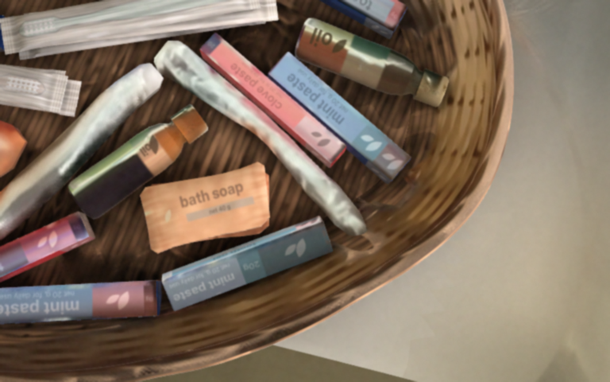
Query: How far off is the orange soap packet located at x=244, y=195 from whoever took this picture? Report lengths in inches. Tell me briefly.
Result: The depth is 18.3 inches.
Query: please estimate depth for the toothpaste carton located at x=140, y=303
Report lengths in inches. Tell me briefly.
Result: Approximately 18.4 inches.
Query: The toothpaste carton located at x=140, y=303 from the orange soap packet located at x=244, y=195, distance? Report lengths in inches. Tell me briefly.
Result: The distance is about 3.8 inches.
Query: Camera distance of the spot at pixel x=160, y=315? Report lengths in inches. Tell me briefly.
Result: About 18.6 inches from the camera.
Query: Estimate depth: the spot at pixel x=145, y=235. Report lengths in inches. Tell me briefly.
Result: It's roughly 19.4 inches from the lens.
Query: 40 inches — is the small oil bottle located at x=371, y=56 closer than that to the camera? Return a boolean.
Result: true
